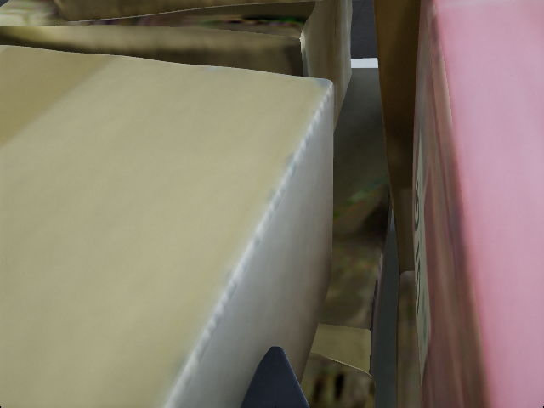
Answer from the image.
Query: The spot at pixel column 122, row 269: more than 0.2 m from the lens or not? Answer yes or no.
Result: no
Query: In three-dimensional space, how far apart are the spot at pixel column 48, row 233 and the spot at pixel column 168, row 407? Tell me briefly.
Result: Around 0.052 m, point to point.
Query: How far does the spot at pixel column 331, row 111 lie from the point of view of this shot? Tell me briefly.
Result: 0.154 m or so.
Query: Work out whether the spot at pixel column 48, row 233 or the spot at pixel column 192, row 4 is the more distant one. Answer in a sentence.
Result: The spot at pixel column 192, row 4 lies farther out.
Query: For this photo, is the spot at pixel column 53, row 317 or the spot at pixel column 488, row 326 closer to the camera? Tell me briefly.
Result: The spot at pixel column 488, row 326, it seems.
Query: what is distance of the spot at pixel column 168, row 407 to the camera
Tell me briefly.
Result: Somewhere near 0.075 m.
